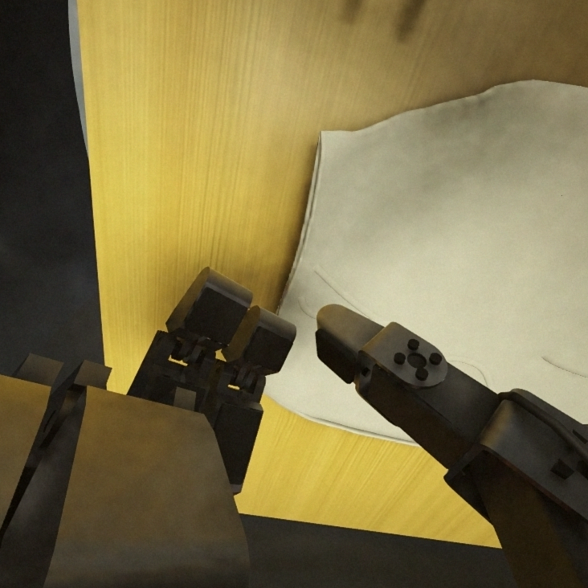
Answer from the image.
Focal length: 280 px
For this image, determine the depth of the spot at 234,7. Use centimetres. about 19.1 cm
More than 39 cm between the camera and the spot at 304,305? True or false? false
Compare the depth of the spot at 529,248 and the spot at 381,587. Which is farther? the spot at 381,587
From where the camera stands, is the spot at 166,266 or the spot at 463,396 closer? the spot at 463,396
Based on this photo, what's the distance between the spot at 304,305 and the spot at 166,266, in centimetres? about 14.8 cm
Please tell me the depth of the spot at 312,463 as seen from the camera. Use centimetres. about 44.2 cm
